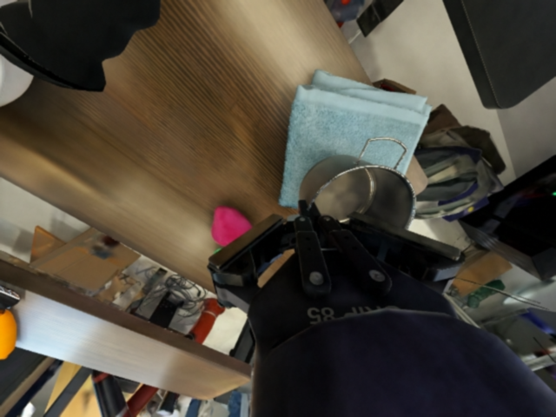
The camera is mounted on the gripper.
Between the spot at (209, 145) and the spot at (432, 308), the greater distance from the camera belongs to the spot at (209, 145).
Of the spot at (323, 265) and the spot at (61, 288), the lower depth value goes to the spot at (323, 265).
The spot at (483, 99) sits 199 millimeters from the camera.
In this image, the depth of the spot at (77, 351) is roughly 227 millimeters.
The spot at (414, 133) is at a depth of 215 millimeters.
